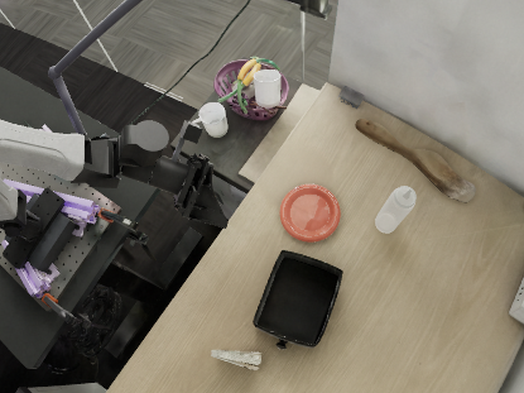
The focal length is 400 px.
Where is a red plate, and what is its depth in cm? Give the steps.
Position in the image: (316, 224)
Endpoints: (288, 192), (330, 234)
Size in pixels = sqrt((330 - 288)^2 + (234 - 192)^2) = 59 px
Physical size ≈ 13.4 cm
Depth = focal length * physical size / size in pixels = 400 * 13.4 / 59 = 90.8 cm
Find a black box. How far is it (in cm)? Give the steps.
Position in the image: (296, 287)
Endpoints: (280, 348), (313, 258)
Size in pixels = sqrt((313 - 280)^2 + (348 - 258)^2) = 96 px
Physical size ≈ 19.4 cm
Depth = focal length * physical size / size in pixels = 400 * 19.4 / 96 = 80.8 cm
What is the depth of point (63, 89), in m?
0.878
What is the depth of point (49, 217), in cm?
88.3
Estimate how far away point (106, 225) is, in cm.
91.9
